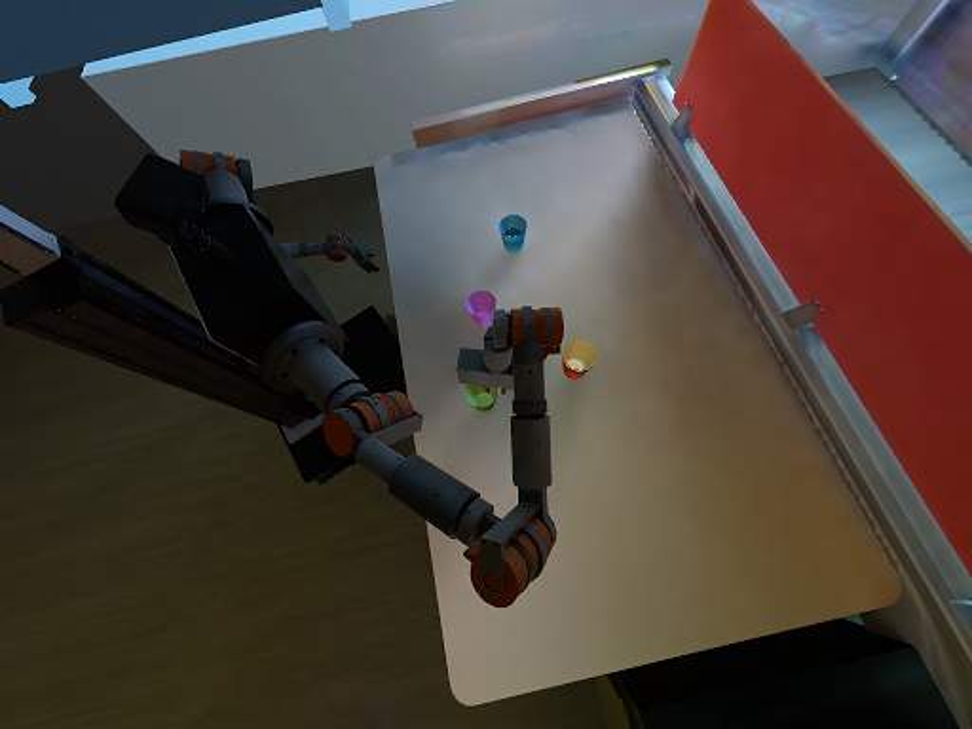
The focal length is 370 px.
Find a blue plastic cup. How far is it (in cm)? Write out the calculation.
Pixel: (511, 230)
Opposite edges: (513, 214), (513, 252)
Size in pixels = 252 - 214 = 38 px
True size ≈ 10.1 cm
Distance = focal length * true size / size in pixels = 370 * 10.1 / 38 = 98.3 cm
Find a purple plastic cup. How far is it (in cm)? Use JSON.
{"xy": [483, 312], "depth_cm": 102.2}
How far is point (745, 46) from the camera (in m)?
0.85
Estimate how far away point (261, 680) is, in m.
1.38
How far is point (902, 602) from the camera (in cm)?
75.3
